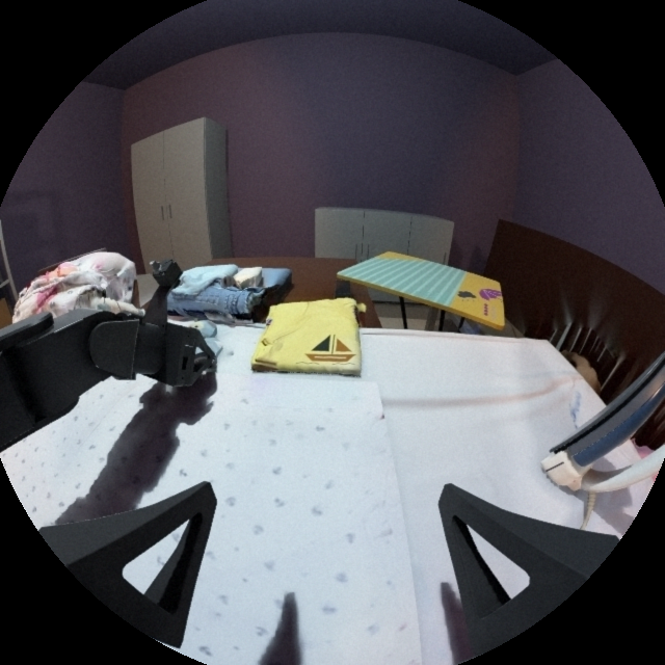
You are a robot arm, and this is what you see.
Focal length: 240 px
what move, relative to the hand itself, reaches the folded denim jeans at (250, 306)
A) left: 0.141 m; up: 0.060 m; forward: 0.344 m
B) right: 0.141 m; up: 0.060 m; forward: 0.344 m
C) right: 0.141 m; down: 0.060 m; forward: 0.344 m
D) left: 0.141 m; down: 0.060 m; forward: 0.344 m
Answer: A
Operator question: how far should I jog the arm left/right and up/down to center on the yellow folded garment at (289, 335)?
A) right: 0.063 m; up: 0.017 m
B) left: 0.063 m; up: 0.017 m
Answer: B
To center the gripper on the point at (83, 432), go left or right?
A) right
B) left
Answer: B
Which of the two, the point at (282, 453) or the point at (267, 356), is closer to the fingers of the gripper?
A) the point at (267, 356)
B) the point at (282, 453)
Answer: B
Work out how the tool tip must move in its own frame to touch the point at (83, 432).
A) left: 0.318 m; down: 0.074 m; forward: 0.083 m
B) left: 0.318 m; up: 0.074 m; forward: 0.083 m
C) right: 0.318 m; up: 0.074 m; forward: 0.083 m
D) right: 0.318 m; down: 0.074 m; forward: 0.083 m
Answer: A
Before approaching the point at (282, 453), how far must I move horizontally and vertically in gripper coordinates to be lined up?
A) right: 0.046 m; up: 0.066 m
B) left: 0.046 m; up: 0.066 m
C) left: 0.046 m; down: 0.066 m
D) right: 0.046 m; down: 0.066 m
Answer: C
